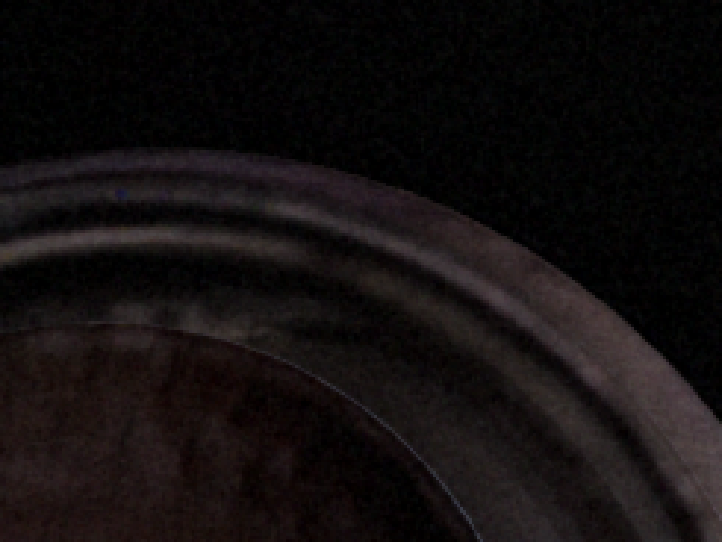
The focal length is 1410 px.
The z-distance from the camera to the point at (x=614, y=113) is 24.9 centimeters.
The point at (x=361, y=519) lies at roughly 18.8 centimeters from the camera.
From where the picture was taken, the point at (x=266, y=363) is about 19.6 centimeters away.
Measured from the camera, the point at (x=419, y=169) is 24.5 centimeters away.
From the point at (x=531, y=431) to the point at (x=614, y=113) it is 6.5 centimeters.
